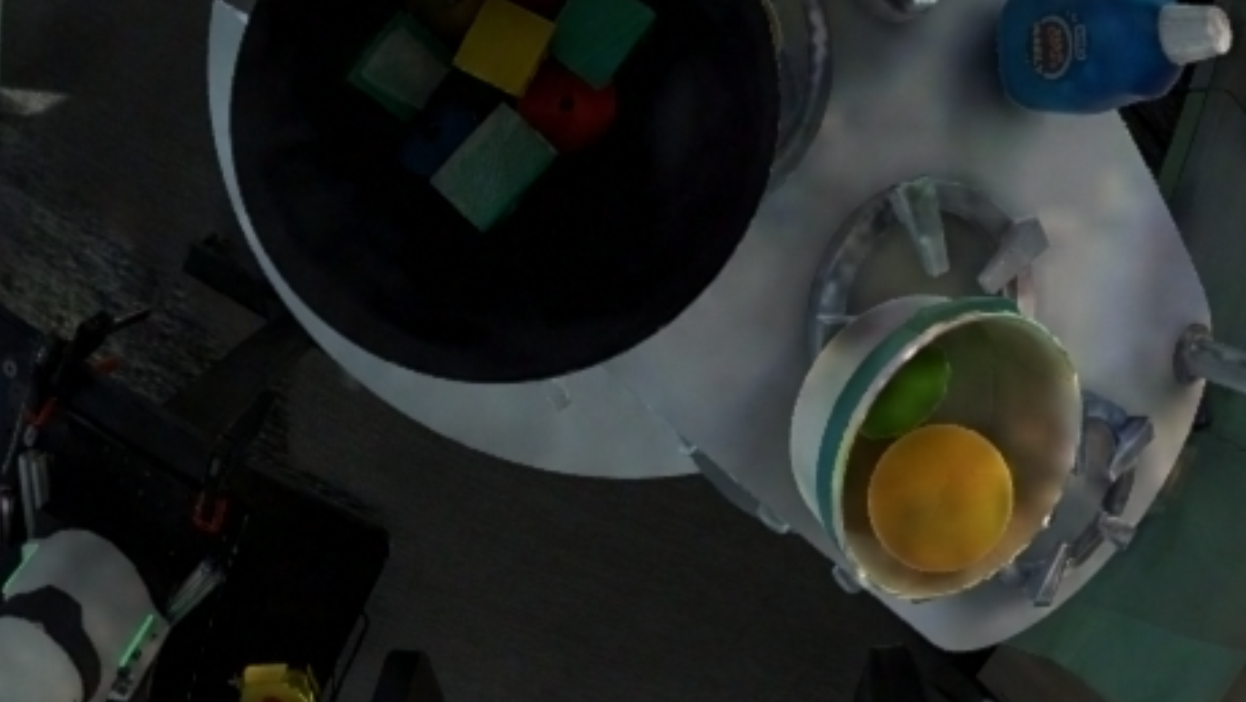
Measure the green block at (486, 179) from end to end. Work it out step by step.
True size ≈ 3.6 cm
Edge pixels: (458, 209), (533, 130)
Apparent size = sqrt((533 - 458)^2 + (209 - 130)^2) = 109 px
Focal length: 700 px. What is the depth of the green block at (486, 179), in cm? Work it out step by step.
Depth = focal length * true size / apparent size = 700 * 3.6 / 109 = 23.1 cm
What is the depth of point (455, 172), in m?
0.224
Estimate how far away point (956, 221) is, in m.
0.320
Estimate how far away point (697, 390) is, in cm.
31.5
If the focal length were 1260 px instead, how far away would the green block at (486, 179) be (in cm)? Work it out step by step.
Depth = focal length * true size / apparent size = 1260 * 3.6 / 109 = 41.6 cm
